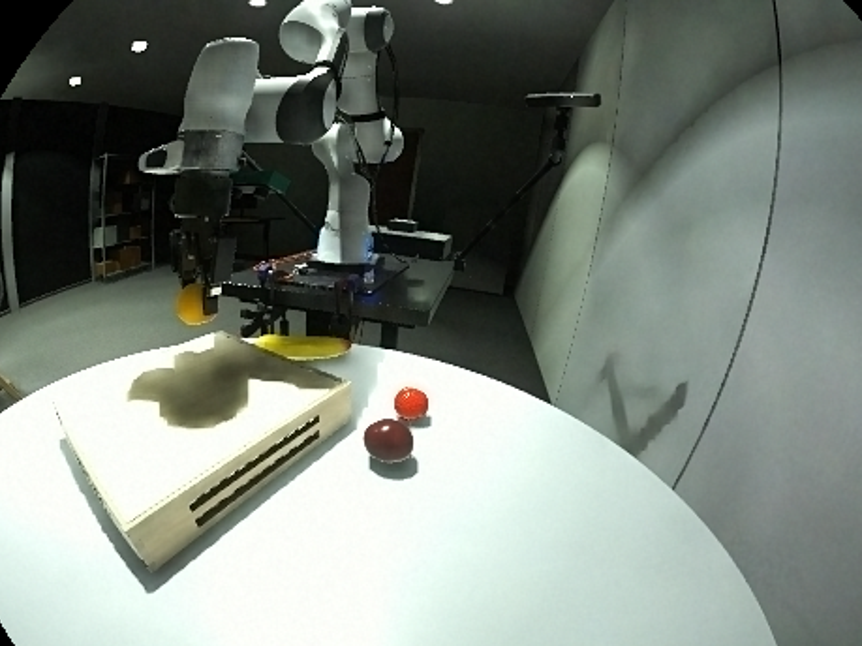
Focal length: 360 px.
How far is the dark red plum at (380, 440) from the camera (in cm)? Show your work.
Actual size: about 5.1 cm
Edges: (362, 440), (412, 440)
Apparent size = 412 - 362 = 50 px
Distance from the camera = focal length * actual size / apparent size = 360 * 5.1 / 50 = 36.7 cm
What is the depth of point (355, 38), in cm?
51.5
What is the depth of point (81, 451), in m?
0.200
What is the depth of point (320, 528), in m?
0.278
